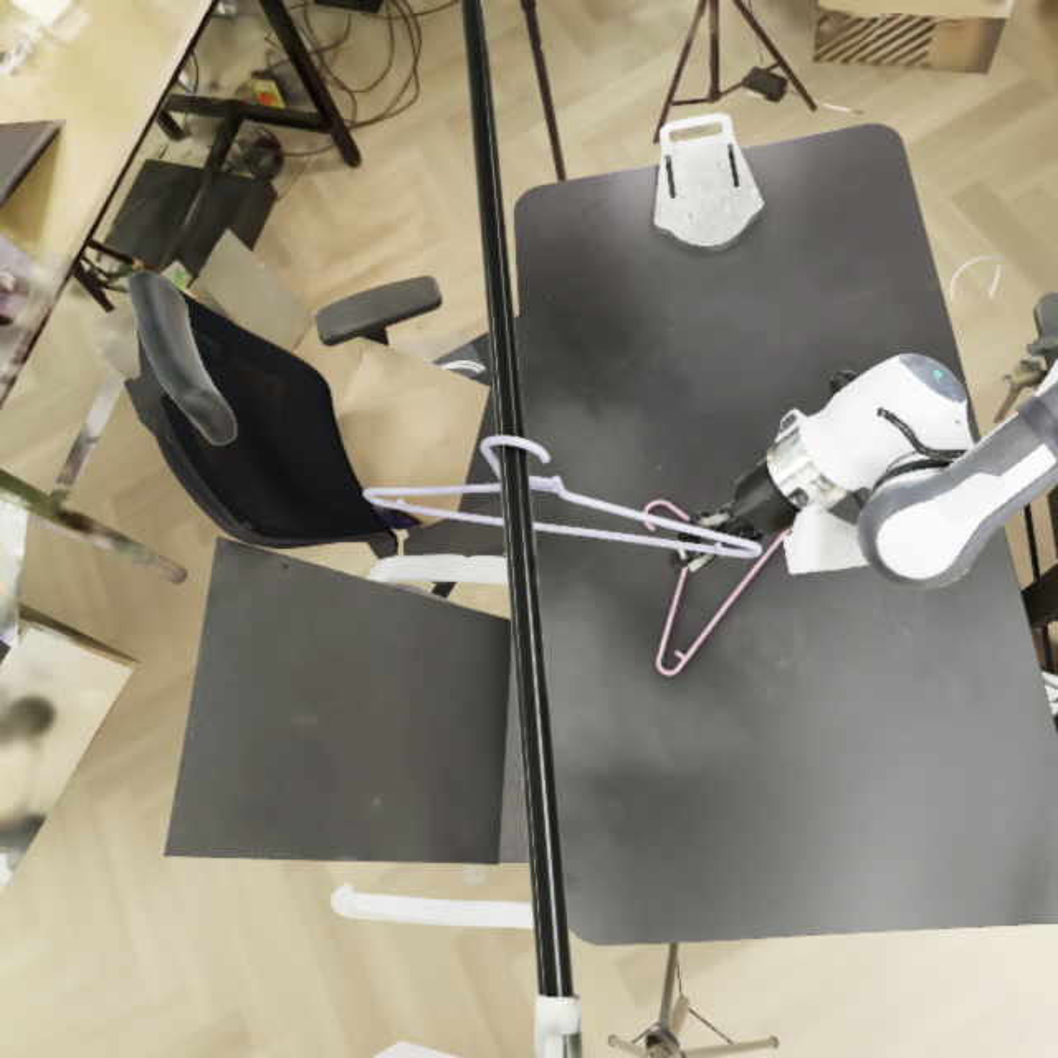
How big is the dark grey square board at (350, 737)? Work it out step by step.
Real size ~ 44.2 cm
Edges: (330, 861), (377, 582)
Apparent size = sqrt((377 - 330)**2 + (861 - 582)**2) = 283 px
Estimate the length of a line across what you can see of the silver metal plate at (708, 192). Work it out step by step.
Real size ~ 17.1 cm
Edges: (657, 183), (755, 183)
Apparent size = 755 - 657 = 98 px
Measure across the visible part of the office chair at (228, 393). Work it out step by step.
Real size ~ 47.9 cm
Edges: (152, 271), (323, 545)
Apparent size = sqrt((323 - 152)**2 + (545 - 271)**2) = 323 px
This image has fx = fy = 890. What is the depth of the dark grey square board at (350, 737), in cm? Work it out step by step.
Distance = focal length * real size / apparent size = 890 * 44.2 / 283 = 139.0 cm
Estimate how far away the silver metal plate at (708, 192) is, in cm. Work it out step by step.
Distance = focal length * real size / apparent size = 890 * 17.1 / 98 = 155.3 cm
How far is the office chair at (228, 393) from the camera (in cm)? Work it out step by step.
Distance = focal length * real size / apparent size = 890 * 47.9 / 323 = 132.0 cm
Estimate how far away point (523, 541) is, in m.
0.648
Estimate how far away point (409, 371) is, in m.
1.842
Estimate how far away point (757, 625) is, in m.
1.342
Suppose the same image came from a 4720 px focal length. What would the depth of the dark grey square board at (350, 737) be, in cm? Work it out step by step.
Distance = focal length * real size / apparent size = 4720 * 44.2 / 283 = 737.2 cm
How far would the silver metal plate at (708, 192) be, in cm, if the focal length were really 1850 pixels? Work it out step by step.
Distance = focal length * real size / apparent size = 1850 * 17.1 / 98 = 322.8 cm
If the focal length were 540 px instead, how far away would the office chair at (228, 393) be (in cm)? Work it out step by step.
Distance = focal length * real size / apparent size = 540 * 47.9 / 323 = 80.1 cm
